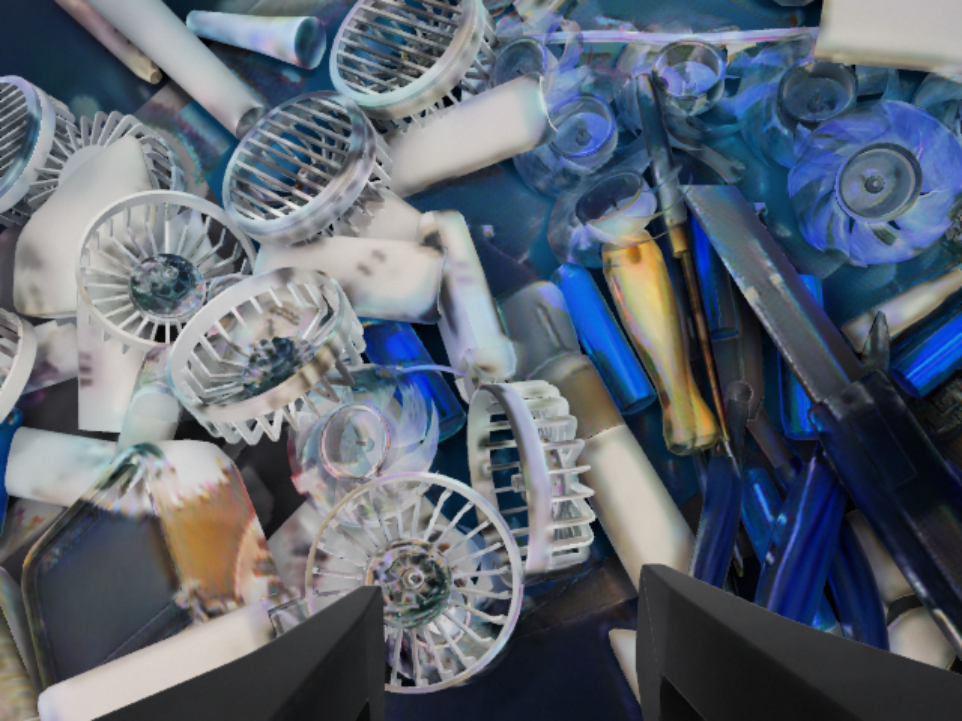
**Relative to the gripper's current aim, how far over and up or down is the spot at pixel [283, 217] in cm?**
7.2 centimeters to the left, 1.3 centimeters up

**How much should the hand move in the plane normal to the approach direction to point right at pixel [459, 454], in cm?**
1.1 centimeters to the left, 6.6 centimeters down

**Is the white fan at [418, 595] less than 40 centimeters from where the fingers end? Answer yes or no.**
yes

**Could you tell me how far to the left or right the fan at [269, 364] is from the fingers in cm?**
7.2 centimeters to the left

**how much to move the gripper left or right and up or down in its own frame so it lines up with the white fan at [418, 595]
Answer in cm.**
2.2 centimeters to the left, 8.8 centimeters down

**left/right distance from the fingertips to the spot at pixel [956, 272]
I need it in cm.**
14.4 centimeters to the right

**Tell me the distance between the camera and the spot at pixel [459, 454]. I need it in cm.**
~32.6 centimeters

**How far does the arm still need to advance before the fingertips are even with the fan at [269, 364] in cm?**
~19.0 centimeters

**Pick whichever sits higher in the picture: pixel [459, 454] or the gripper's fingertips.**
pixel [459, 454]

